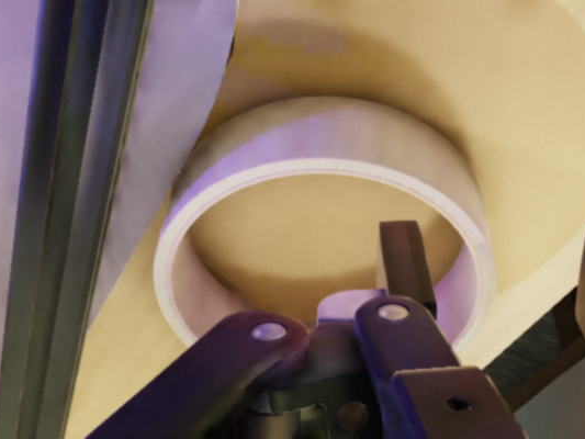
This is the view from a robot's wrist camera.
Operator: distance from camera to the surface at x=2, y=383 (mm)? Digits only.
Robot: 236
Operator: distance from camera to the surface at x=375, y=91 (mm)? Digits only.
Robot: 196
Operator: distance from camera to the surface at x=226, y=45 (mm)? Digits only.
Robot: 183
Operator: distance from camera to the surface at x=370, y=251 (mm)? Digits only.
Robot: 231
